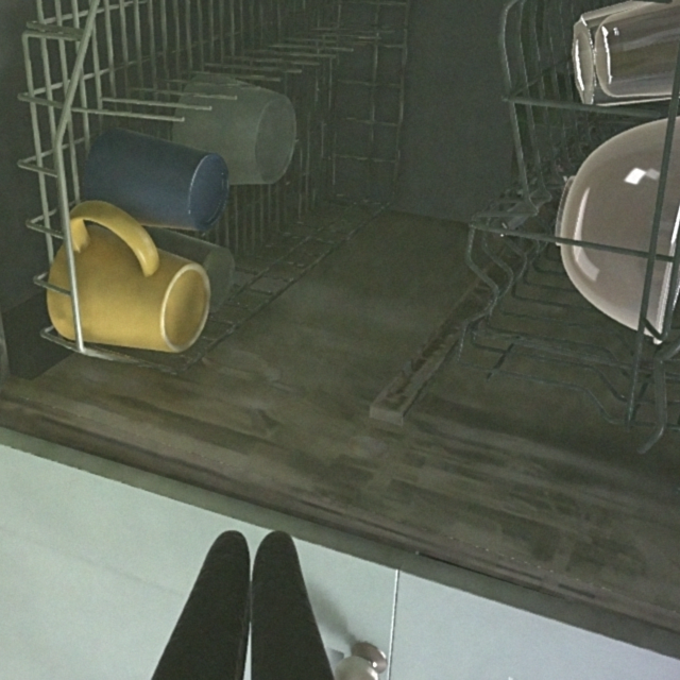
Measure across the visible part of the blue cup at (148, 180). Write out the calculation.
True size ≈ 11.0 cm
Edge pixels: (85, 164), (227, 201)
Size in the image = √((227 − 85)² + (201 − 164)²) = 147 px
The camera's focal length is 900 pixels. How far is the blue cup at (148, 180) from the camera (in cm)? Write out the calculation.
Depth = focal length × true size ÷ size in the image = 900 × 11.0 ÷ 147 = 67.3 cm
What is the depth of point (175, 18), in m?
0.74
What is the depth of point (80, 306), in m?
0.66
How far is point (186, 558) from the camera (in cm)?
65.5
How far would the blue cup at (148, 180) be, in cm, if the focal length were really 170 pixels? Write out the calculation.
Depth = focal length × true size ÷ size in the image = 170 × 11.0 ÷ 147 = 12.7 cm
